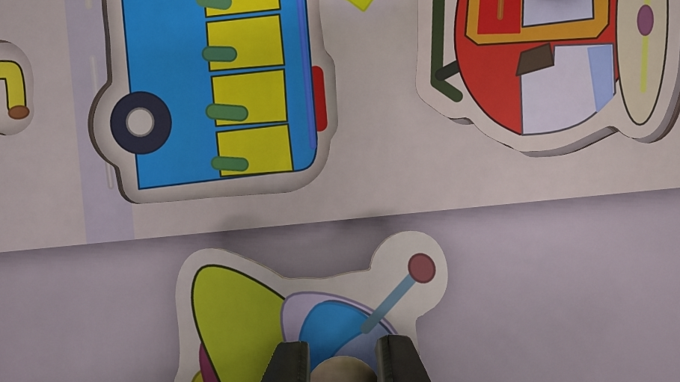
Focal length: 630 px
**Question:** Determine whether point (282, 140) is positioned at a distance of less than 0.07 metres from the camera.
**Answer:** no

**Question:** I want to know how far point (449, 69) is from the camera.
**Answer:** 0.140 metres

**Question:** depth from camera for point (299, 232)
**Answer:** 0.148 metres

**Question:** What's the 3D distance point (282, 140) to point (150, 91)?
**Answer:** 0.032 metres

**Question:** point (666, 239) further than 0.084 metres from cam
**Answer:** yes

